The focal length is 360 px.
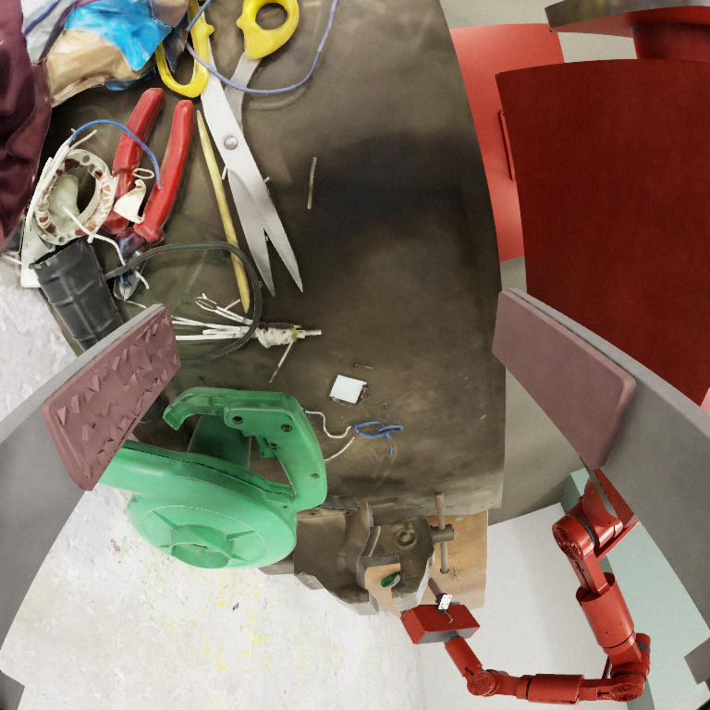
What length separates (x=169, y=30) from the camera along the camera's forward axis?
5.66 inches

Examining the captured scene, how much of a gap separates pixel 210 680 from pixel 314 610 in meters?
0.43

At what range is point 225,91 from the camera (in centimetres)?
20.8

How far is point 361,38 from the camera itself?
0.19 m

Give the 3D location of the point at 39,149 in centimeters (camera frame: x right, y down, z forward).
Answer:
(-24.7, -16.1, 16.6)

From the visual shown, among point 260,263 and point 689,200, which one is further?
point 260,263

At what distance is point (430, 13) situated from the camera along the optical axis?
179mm

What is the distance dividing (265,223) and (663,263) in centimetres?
27.6

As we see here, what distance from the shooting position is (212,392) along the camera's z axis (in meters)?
0.31

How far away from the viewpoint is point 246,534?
0.28 meters

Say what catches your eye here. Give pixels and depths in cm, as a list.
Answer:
- stator [45, 208]: 18.3 cm
- green fan base housing [214, 440]: 35.5 cm
- green plastic top cover [164, 492]: 24.4 cm

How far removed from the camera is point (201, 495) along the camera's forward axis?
25.0 cm

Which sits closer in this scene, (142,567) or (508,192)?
(142,567)

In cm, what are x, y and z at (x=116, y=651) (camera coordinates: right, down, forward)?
(-24.7, 30.8, 21.9)

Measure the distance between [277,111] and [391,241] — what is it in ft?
0.48

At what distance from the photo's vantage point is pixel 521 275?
44.72 inches

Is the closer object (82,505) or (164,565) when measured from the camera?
(82,505)

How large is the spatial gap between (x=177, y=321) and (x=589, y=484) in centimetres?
51.0
